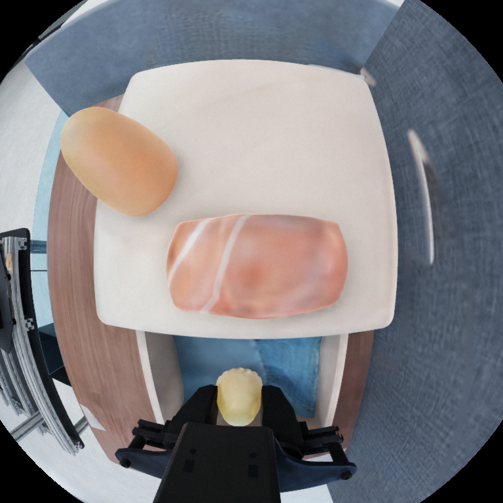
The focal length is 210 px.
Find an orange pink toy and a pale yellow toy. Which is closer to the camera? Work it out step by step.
Orange pink toy: at (309, 259), depth ≈ 5.3 cm
Pale yellow toy: at (240, 391), depth ≈ 9.9 cm
Compare the depths: 5.3 < 9.9
Answer: orange pink toy
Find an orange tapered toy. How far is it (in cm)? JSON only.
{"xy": [133, 179], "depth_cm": 5.6}
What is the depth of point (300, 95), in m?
0.082
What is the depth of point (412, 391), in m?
0.112
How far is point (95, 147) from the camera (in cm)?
3.9
